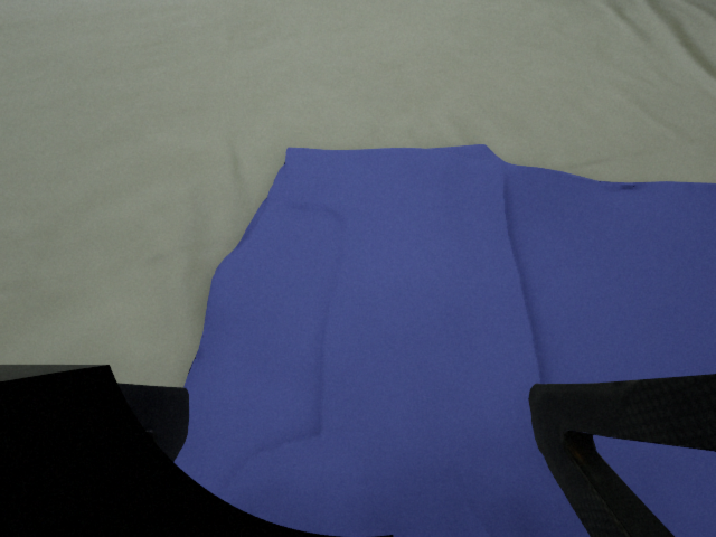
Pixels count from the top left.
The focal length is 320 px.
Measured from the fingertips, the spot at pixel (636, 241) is 23 cm away.
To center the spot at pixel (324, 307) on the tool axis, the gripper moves 2 cm to the left and 2 cm up.
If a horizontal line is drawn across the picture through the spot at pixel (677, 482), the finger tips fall above it.
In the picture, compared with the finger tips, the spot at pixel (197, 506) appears lower.
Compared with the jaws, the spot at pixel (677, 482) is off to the right.
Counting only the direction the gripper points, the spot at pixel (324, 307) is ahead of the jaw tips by 8 cm.
